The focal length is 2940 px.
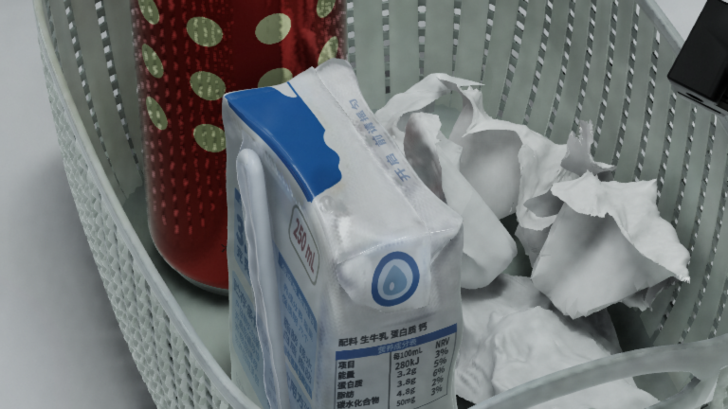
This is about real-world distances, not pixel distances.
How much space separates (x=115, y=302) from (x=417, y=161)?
0.290ft

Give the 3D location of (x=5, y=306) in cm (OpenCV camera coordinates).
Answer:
(-10.0, 2.9, 82.5)

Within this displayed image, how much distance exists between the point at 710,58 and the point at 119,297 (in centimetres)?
21.4

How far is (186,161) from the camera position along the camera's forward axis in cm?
78.2

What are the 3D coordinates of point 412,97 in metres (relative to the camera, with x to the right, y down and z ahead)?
(0.014, -0.030, 0.828)

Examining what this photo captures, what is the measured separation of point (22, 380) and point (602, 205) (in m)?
0.17

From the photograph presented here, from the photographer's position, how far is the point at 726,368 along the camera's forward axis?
69.3 cm

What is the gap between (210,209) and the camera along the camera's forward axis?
791mm

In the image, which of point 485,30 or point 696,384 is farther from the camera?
point 485,30

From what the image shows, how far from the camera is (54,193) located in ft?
2.81

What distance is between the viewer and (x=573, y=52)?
82.3cm

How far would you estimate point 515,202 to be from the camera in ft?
2.70

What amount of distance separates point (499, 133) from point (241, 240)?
0.10m

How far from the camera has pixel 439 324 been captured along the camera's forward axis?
70.8 centimetres

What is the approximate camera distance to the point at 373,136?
715mm

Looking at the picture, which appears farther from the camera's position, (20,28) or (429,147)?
(20,28)

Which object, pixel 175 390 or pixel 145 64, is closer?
pixel 175 390

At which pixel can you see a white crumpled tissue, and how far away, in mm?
[589,222], 778 mm
